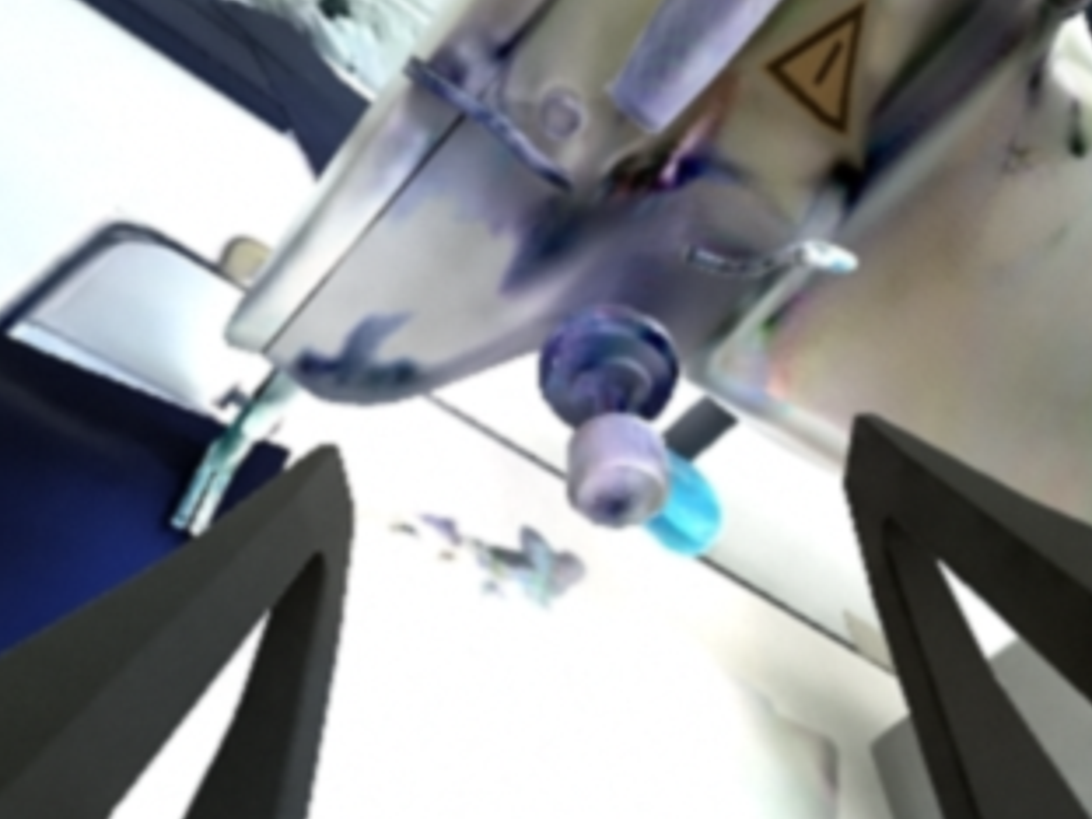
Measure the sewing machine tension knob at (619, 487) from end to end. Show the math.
True size ≈ 1.6 cm
Edges: (619, 413), (619, 528)
Apparent size = 528 - 413 = 115 px
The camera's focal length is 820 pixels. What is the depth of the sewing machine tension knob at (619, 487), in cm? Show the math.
Distance = focal length · true size / apparent size = 820 · 1.6 / 115 = 11.4 cm
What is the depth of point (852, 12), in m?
0.112
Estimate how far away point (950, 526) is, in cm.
8.8
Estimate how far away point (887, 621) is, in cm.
10.7
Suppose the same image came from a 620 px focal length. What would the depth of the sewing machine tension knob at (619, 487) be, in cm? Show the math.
Distance = focal length · true size / apparent size = 620 · 1.6 / 115 = 8.6 cm
